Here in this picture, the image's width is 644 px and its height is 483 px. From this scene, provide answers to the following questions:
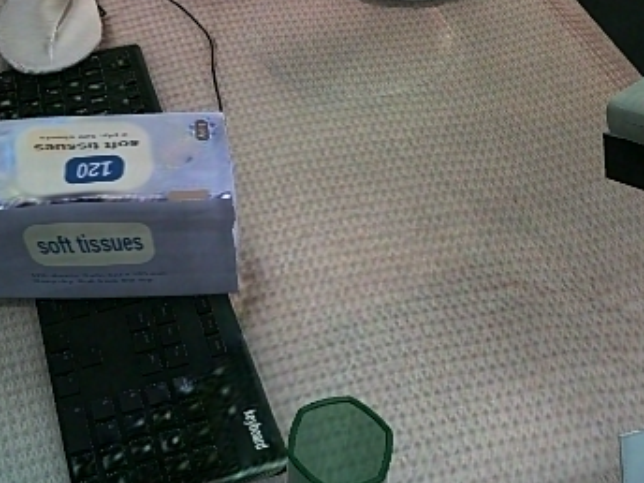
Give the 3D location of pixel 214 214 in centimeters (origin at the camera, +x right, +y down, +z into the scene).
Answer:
(-7.3, -1.8, 64.2)

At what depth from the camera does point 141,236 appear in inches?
25.83

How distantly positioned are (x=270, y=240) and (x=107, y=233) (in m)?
0.165

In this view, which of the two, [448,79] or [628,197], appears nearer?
[628,197]

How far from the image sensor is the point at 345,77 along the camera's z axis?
904 mm

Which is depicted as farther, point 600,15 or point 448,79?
point 600,15

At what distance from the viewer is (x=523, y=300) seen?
75.8cm

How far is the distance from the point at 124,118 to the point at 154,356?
0.173 metres

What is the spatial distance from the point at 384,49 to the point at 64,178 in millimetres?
402

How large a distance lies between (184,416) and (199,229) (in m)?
0.128

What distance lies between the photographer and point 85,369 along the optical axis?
2.206 ft

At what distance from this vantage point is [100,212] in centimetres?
63.1

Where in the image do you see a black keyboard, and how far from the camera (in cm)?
[206,424], 64.9 cm

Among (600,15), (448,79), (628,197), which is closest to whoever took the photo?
(628,197)

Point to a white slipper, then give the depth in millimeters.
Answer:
(47, 36), 880 millimeters

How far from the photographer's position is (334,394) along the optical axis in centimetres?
69.3

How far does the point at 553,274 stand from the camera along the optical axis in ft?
2.547

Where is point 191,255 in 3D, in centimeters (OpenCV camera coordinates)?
(-9.3, 1.0, 67.3)

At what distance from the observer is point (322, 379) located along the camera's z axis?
0.700 meters
